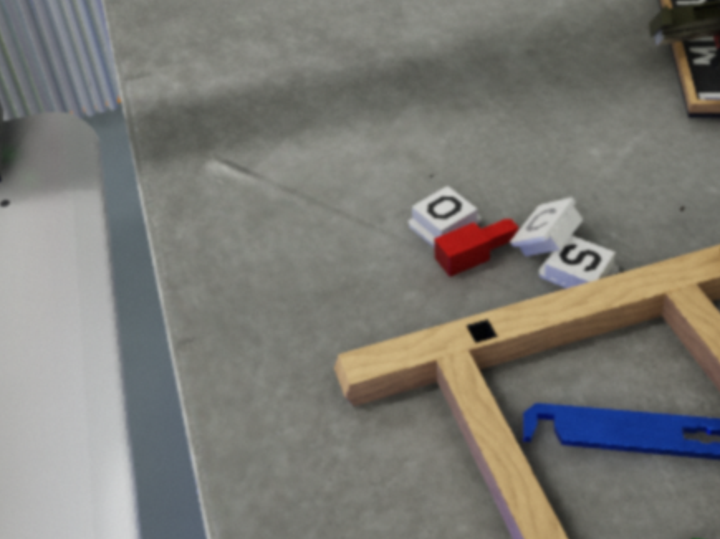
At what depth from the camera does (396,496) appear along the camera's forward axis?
0.376m

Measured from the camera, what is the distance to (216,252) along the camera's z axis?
46.7 cm

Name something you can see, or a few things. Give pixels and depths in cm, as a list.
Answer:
- stay [626, 438]: 38.2 cm

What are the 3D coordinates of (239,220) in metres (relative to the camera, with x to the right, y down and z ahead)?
(-0.063, -0.026, 0.481)

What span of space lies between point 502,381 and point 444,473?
50 mm

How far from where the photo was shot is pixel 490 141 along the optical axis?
51.0 centimetres

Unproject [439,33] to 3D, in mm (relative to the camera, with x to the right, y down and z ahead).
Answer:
(50, -150, 583)

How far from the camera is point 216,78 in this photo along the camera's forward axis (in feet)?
1.864

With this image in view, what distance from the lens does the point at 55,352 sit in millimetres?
429

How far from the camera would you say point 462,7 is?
601 millimetres

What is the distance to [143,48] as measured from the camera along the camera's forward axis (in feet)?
1.960

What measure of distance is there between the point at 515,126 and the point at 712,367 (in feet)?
0.575

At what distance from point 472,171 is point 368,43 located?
13.6 centimetres

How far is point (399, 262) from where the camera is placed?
0.455 m
